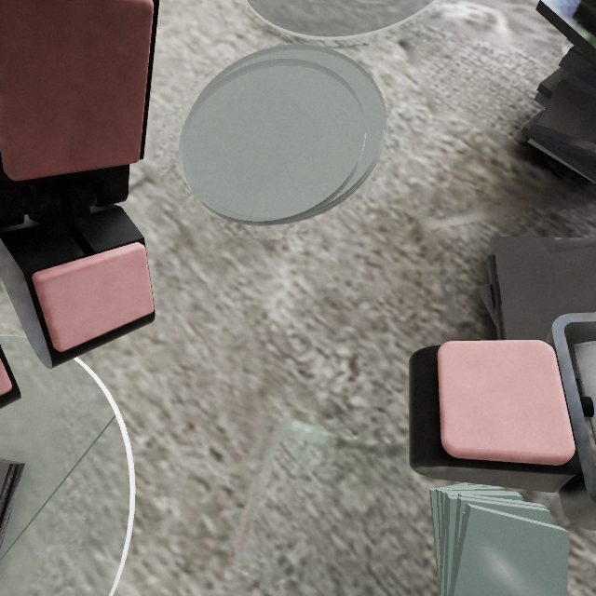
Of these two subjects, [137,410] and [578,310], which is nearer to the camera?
[578,310]

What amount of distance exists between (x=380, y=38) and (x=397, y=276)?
14.8 cm

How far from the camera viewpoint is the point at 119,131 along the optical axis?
0.074 metres

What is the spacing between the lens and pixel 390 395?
0.181m

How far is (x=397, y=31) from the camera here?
23.8 centimetres

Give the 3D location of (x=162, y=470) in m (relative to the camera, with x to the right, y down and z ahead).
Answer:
(-0.062, 0.080, 0.188)

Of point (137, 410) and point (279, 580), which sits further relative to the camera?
point (137, 410)

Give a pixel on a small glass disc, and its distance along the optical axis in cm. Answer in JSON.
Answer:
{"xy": [300, 126], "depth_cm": 21.0}

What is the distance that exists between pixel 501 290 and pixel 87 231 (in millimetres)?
154

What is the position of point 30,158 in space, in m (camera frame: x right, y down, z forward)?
(-0.043, -0.023, 0.066)

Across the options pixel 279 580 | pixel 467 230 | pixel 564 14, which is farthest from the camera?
pixel 467 230

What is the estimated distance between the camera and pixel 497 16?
22.9 centimetres

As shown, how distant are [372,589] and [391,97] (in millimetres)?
237

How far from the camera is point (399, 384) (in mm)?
182

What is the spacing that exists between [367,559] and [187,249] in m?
0.167

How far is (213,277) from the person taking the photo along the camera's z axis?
0.694ft

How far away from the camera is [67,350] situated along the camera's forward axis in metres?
0.091

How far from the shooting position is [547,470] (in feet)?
0.220
